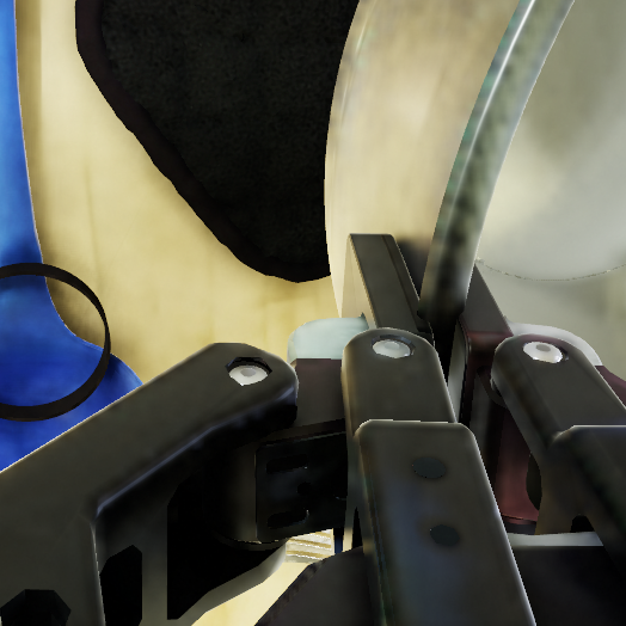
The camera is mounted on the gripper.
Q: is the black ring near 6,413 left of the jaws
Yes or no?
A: Yes
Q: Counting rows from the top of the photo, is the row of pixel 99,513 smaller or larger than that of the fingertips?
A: Larger
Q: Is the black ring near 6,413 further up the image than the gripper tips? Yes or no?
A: No
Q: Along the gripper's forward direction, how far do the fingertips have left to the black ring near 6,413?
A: Approximately 17.7 cm
